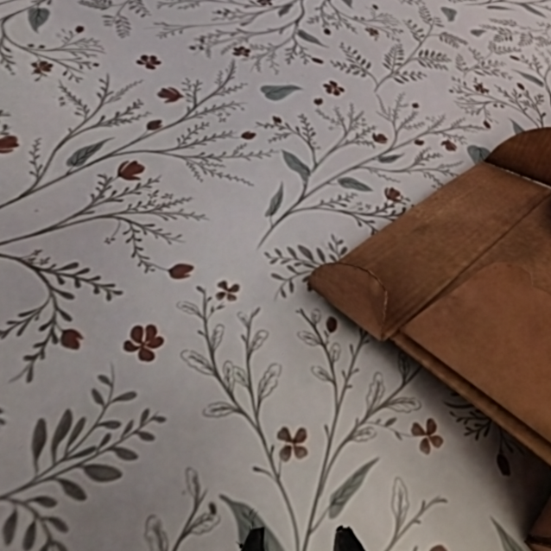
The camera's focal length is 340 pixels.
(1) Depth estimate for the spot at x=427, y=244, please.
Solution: It's 195 mm away.
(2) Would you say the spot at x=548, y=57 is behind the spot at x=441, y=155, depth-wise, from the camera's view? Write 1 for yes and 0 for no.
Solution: 1
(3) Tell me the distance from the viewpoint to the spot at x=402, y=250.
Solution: The spot at x=402, y=250 sits about 193 mm away.
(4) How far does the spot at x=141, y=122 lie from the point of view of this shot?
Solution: Somewhere near 220 mm.
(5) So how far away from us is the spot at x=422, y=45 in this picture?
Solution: Looks like 319 mm.
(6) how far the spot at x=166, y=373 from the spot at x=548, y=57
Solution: My estimate is 473 mm.
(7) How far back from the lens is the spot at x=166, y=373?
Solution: Roughly 155 mm.
